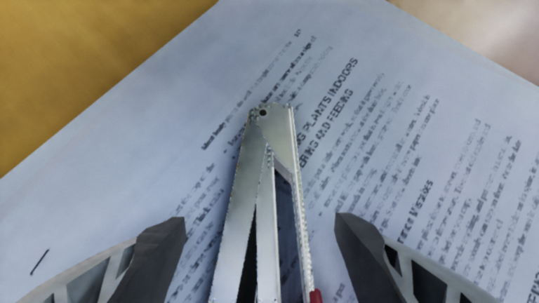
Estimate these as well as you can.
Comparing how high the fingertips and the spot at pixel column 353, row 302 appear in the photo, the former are higher.
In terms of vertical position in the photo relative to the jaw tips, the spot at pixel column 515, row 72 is further up.
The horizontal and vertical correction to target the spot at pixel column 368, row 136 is 45 mm right and 19 mm up.
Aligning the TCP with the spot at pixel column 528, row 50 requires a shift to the right.
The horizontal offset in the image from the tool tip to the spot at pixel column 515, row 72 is 119 mm right.
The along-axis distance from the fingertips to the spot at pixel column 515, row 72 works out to 71 mm.
